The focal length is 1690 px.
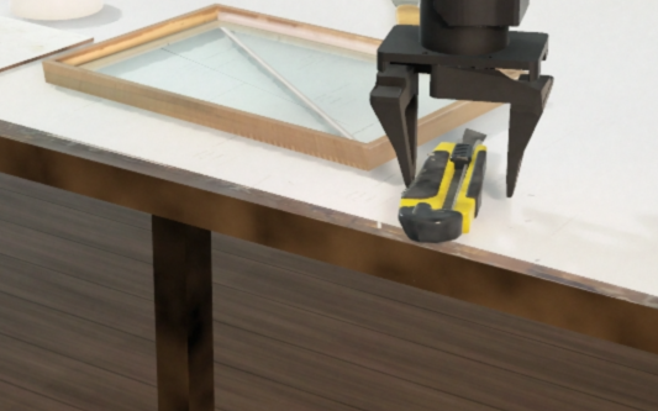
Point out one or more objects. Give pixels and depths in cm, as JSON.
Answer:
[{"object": "white strip", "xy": [285, 83], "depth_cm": 130.9}]

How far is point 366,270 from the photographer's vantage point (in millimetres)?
1082

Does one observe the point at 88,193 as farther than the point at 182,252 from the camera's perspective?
No

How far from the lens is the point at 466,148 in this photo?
115.5cm

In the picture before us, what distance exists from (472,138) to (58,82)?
34.3cm

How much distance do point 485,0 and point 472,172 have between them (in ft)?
0.445

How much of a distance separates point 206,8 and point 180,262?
1.556ft

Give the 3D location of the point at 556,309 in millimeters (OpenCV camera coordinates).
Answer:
(136, 62, 1011)

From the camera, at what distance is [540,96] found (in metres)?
1.046

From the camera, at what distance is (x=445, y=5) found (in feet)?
3.400

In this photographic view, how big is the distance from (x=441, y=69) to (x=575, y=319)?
0.177m

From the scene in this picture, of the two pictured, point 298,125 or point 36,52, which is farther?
point 36,52

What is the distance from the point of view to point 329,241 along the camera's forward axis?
1.091m

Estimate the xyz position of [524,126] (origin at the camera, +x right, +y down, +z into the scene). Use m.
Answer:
(0.122, -0.049, 1.059)

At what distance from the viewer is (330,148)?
3.864 feet

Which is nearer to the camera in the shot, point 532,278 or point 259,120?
point 532,278

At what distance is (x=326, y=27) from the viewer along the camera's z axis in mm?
1422

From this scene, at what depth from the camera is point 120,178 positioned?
1.175 metres
